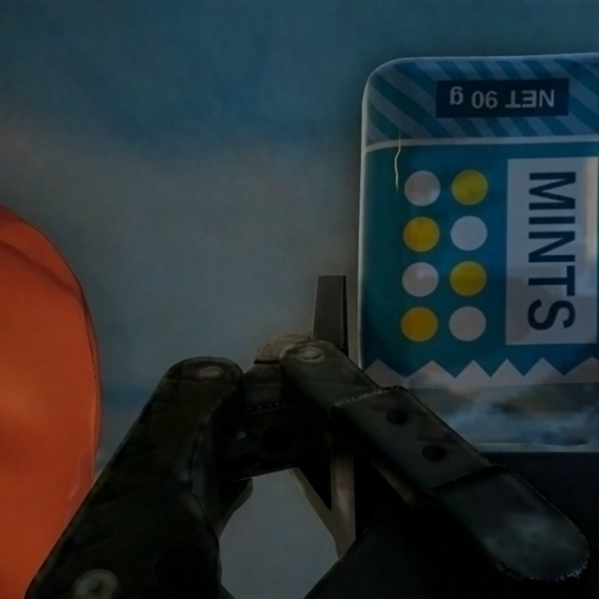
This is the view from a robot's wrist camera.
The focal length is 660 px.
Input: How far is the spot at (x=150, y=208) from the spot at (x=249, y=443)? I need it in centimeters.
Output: 9.4 cm
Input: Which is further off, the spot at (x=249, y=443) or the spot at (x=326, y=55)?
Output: The spot at (x=326, y=55)
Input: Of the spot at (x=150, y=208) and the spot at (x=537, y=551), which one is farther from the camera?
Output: The spot at (x=150, y=208)
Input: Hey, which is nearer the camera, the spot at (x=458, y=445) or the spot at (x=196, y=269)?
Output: The spot at (x=458, y=445)
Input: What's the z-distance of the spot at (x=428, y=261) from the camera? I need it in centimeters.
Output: 14.6 cm
